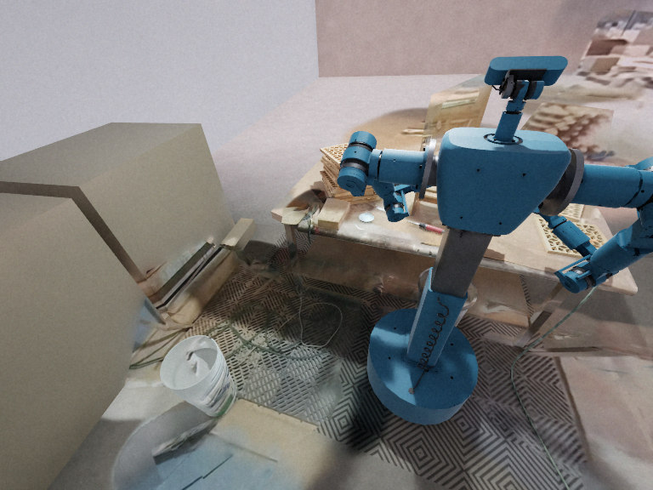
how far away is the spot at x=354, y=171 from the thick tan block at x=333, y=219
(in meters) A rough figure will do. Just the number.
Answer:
0.63
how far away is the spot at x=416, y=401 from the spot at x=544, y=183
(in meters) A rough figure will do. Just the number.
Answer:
1.07
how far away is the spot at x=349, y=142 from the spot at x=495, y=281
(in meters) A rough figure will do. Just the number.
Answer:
1.59
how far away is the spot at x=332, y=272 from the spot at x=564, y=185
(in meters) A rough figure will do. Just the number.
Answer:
1.46
